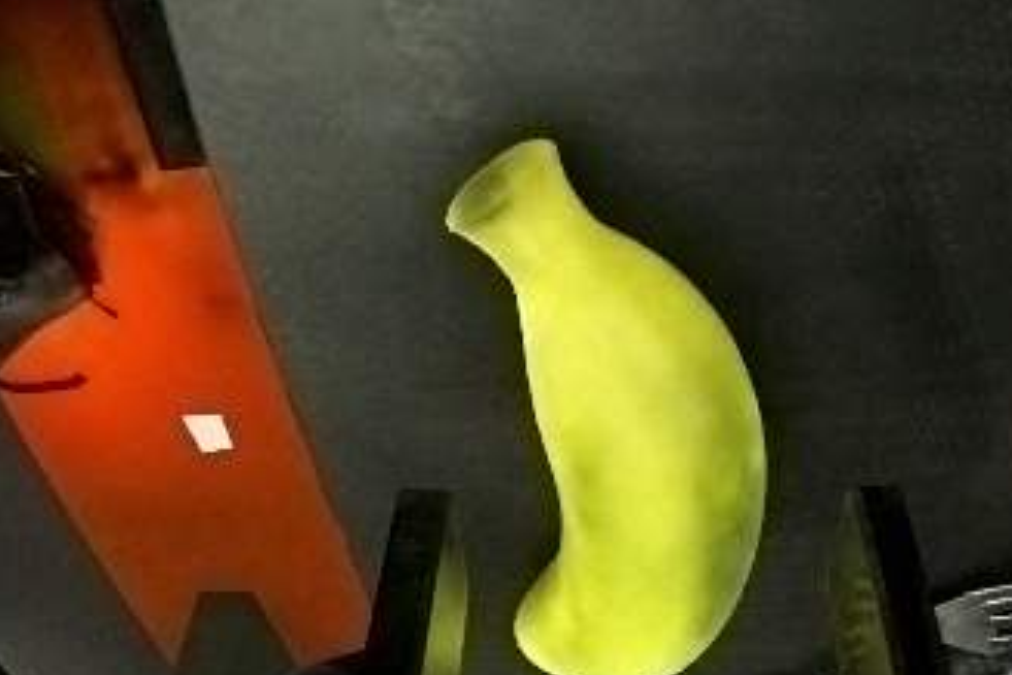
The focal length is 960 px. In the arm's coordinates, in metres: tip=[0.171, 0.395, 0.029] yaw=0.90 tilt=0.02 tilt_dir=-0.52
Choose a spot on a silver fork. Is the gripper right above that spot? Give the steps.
Silver fork: at (973, 623)
Spot straight below the gripper: (645, 418)
Gap right in the image ≈ 0.068 m
Gap up in the image ≈ -0.058 m
Image right, in the arm's axes = (cos(yaw), sin(yaw)) = (cos(0.90), sin(0.90)) = (0.622, 0.783)
Image up, in the arm's axes = (-sin(yaw), cos(yaw)) = (-0.783, 0.622)
Move = gap right * image right + gap up * image up = 0.068 * (0.622, 0.783) + (-0.058) * (-0.783, 0.622) = (0.088, 0.017) m
Goal = tip + move = (0.171, 0.395) + (0.088, 0.017) = (0.259, 0.412) m
Length of the move = sqrt(0.088^2 + 0.017^2) = 0.090 m
Lined up (within 0.02 m)? 0.090 >= 0.02, so no
